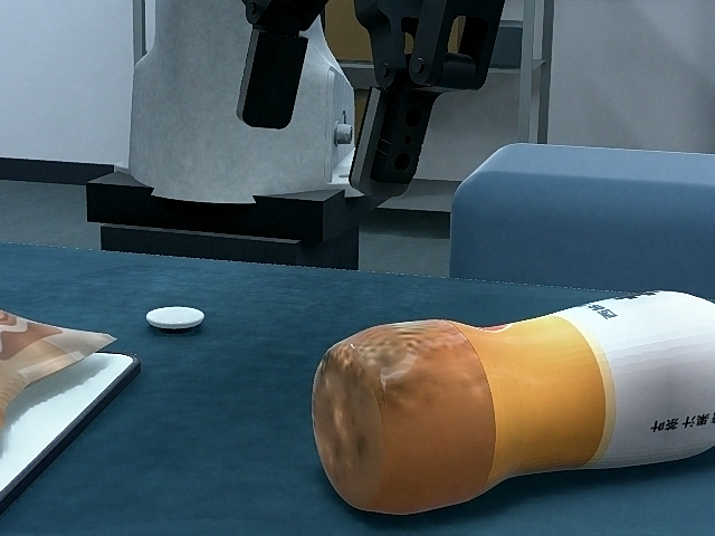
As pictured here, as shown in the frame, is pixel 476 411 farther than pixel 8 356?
No

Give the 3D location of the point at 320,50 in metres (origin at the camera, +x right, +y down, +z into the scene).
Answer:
(-0.025, -0.148, 0.968)

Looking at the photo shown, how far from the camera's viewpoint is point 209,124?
3.066ft

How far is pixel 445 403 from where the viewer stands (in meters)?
0.480

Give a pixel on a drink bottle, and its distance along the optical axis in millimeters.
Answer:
(641, 403), 520 millimeters

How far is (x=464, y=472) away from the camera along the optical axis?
0.488 m

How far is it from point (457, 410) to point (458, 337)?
0.097ft

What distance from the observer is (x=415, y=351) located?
48.7 cm

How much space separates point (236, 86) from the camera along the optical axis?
930 mm

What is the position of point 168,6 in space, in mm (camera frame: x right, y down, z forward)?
(-125, -173, 939)

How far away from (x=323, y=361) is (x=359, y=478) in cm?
4.5

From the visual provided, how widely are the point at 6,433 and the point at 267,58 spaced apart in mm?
179

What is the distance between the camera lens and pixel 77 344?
24.56 inches

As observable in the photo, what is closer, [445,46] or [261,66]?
[445,46]

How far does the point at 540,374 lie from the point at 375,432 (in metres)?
0.068

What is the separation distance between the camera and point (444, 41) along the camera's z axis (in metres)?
0.462

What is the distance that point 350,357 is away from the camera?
19.32 inches

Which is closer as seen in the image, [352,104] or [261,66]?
[261,66]
